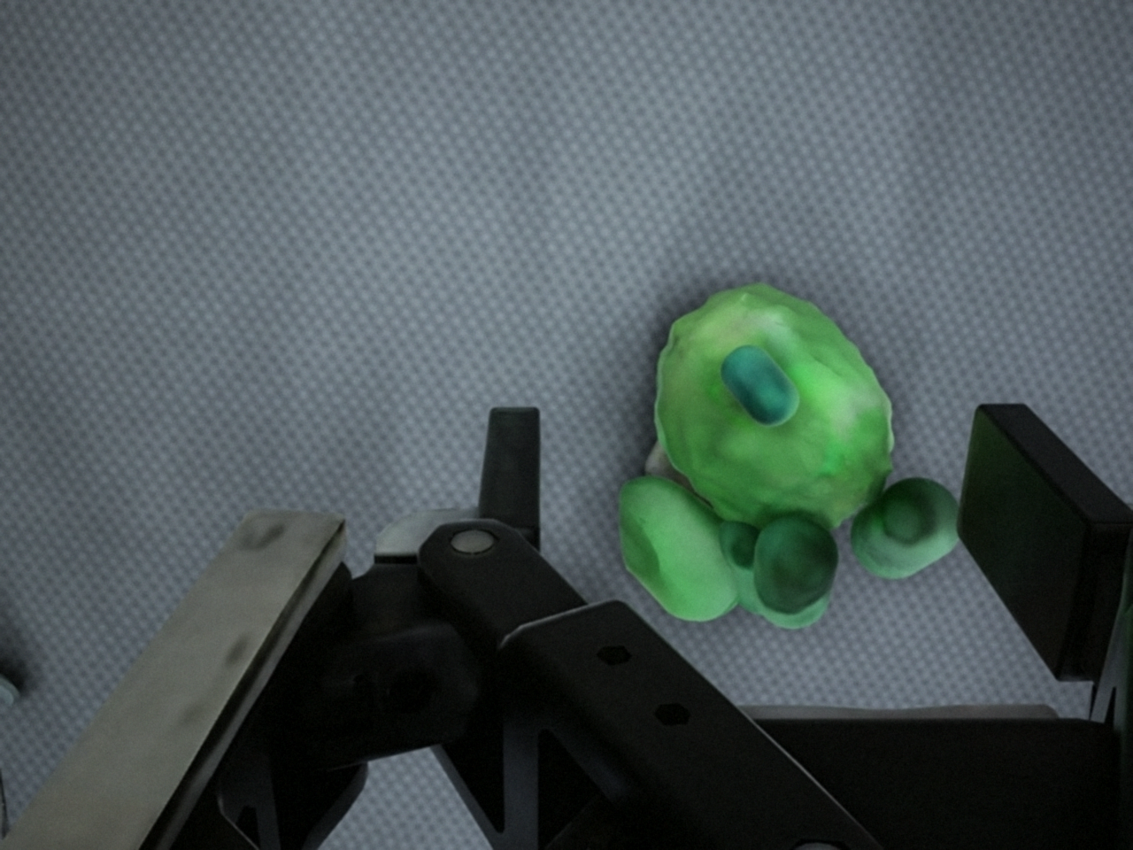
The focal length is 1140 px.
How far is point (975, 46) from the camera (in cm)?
19.9
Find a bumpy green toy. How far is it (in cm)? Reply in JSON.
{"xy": [797, 419], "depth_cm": 17.6}
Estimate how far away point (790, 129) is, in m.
0.200
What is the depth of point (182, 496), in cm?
21.0
